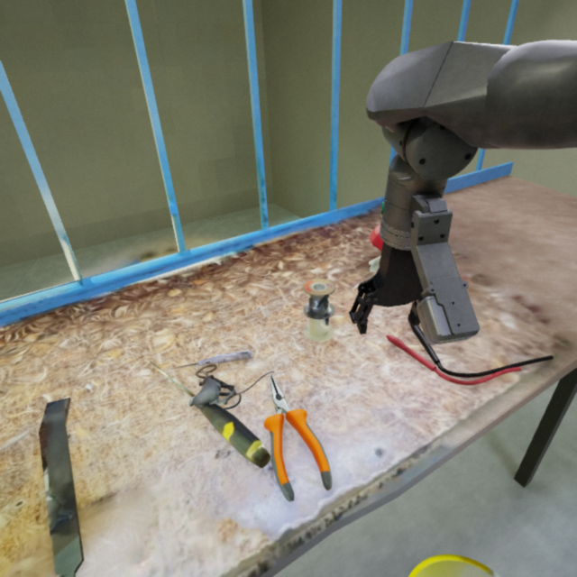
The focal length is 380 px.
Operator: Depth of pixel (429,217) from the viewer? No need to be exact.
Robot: 34cm
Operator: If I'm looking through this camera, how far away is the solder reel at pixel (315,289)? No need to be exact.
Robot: 59cm
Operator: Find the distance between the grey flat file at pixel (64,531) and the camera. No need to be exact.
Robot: 39cm
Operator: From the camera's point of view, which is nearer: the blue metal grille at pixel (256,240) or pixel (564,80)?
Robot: pixel (564,80)
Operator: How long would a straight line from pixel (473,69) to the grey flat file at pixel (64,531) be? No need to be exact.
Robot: 55cm
